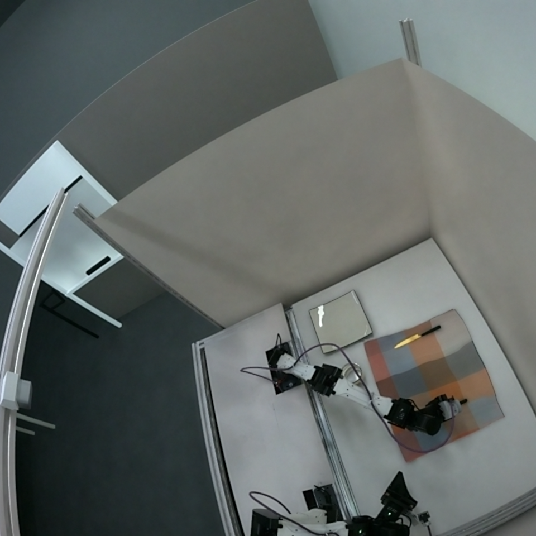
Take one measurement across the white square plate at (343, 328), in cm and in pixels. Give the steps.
True size ≈ 21.7 cm
Opposite edges: (316, 333), (364, 311)
Size in pixels = √((364 − 316)² + (333 − 311)²) = 53 px
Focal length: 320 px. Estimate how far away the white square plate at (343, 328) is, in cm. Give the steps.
Depth = focal length × true size ÷ size in pixels = 320 × 21.7 ÷ 53 = 131.0 cm
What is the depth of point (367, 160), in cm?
99.7
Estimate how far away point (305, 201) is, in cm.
106.0
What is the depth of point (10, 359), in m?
0.401
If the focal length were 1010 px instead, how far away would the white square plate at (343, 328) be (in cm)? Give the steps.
Depth = focal length × true size ÷ size in pixels = 1010 × 21.7 ÷ 53 = 413.5 cm
